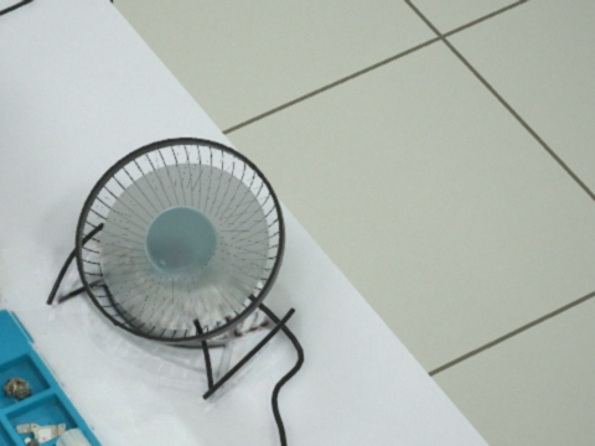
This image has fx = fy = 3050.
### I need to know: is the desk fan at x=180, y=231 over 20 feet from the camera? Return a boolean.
false

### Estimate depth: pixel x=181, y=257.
approx. 7.1 feet

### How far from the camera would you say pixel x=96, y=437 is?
approx. 7.0 feet

